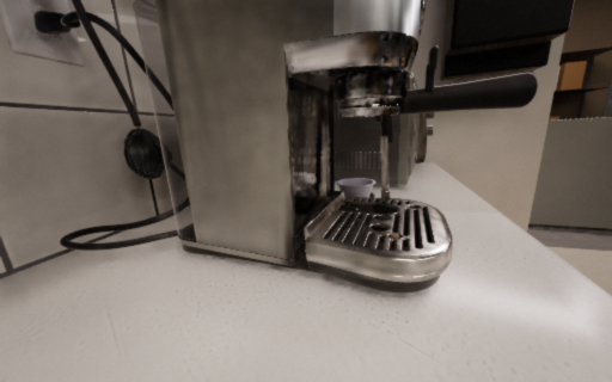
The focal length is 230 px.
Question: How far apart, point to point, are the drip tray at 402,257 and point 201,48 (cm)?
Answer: 26.6 cm

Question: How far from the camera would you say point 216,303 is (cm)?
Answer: 21.9 cm

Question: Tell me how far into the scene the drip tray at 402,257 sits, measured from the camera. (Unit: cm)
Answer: 19.7 cm

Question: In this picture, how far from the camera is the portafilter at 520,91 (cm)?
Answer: 21.1 cm

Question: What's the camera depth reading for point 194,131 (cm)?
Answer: 25.2 cm

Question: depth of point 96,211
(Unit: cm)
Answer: 37.1 cm

